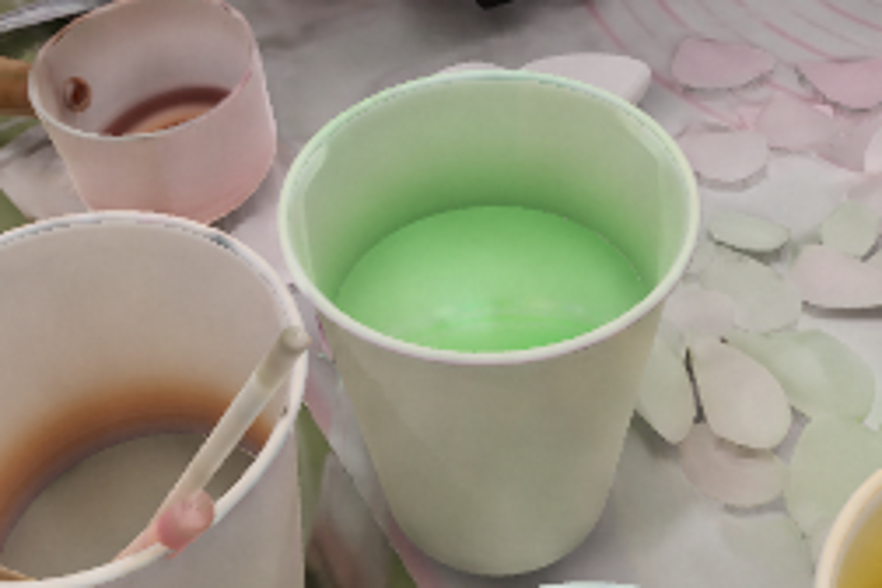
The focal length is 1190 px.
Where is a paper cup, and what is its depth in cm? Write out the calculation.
Location: (460, 197)
Endpoints: (388, 499), (540, 73)
Size in the image = √((540 - 388)² + (499 - 73)²) = 452 px
Physical size ≈ 9.5 cm
Depth = focal length · physical size / size in the image = 1190 · 9.5 / 452 = 25.0 cm
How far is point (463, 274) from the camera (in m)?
0.25
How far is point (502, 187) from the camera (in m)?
0.27
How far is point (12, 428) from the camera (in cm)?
23.8
